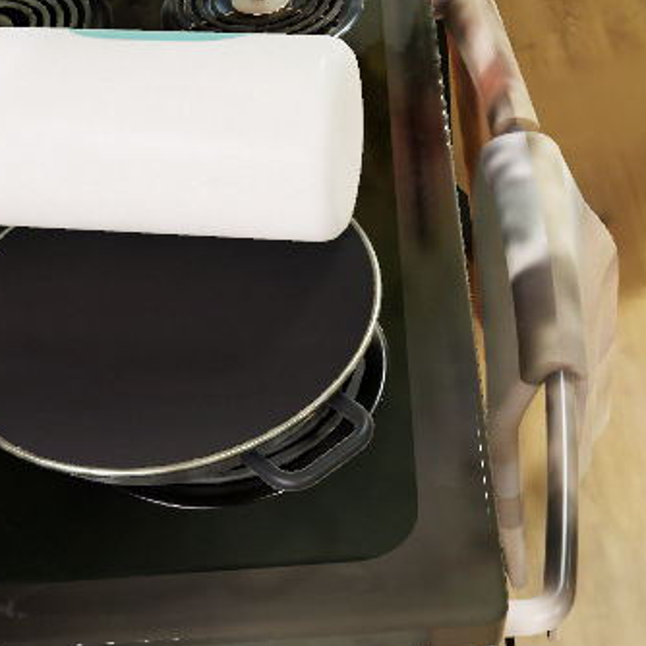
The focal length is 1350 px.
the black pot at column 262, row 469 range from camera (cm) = 72
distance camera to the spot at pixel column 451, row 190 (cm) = 94
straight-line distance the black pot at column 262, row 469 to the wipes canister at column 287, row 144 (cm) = 18
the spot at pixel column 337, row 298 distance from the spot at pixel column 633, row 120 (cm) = 181
